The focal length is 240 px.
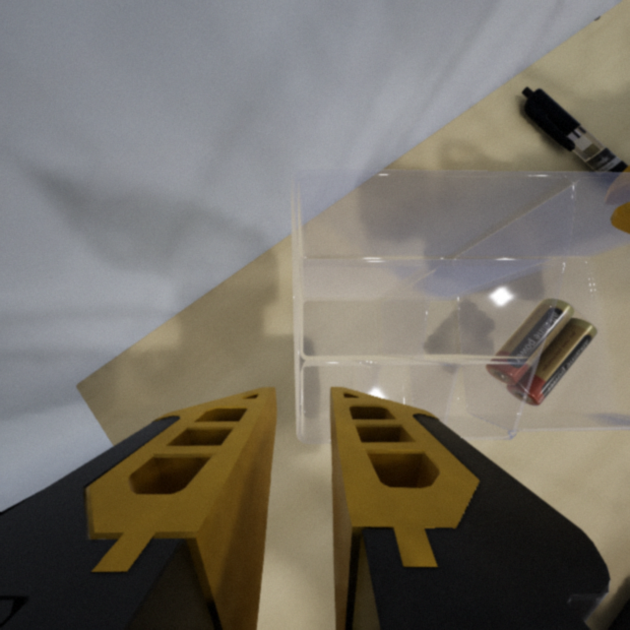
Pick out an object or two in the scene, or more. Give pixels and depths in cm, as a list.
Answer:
- black pen (566, 138): 18.4 cm

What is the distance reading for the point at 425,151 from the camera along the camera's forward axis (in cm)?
18.8

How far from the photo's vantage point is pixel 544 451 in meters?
0.16

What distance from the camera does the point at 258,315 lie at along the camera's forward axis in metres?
0.17

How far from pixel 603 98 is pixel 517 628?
13.91 inches

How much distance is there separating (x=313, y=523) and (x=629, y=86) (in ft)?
1.39

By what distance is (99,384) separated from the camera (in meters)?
0.16

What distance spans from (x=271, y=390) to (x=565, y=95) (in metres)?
0.33

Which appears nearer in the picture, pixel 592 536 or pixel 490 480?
pixel 490 480

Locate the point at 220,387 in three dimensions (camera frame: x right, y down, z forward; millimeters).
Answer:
(-64, 48, 159)

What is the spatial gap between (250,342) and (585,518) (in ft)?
0.81

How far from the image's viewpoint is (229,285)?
0.17 m

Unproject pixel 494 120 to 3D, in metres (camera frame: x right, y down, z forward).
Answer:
(0.146, -0.158, 0.193)

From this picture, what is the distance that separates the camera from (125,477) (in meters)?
0.04

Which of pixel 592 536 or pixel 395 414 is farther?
pixel 592 536

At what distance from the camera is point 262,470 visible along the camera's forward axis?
0.210 feet

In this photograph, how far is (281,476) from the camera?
15.3cm
